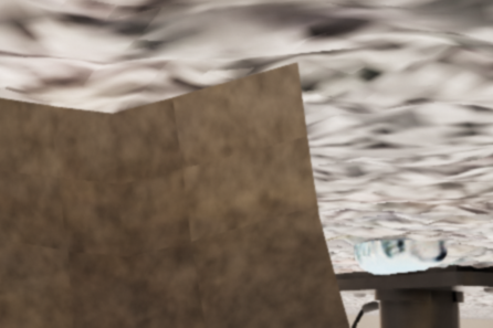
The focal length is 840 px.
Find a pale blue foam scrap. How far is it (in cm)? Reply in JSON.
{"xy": [396, 254], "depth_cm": 43.9}
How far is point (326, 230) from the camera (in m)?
0.411
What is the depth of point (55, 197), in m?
0.134
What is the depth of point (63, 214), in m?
0.134
